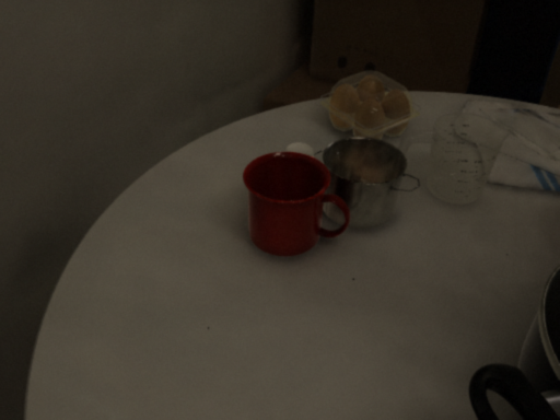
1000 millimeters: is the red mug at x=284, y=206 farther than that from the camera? No
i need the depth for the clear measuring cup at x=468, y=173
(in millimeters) About 675 millimeters
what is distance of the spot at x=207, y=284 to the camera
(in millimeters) About 599 millimeters
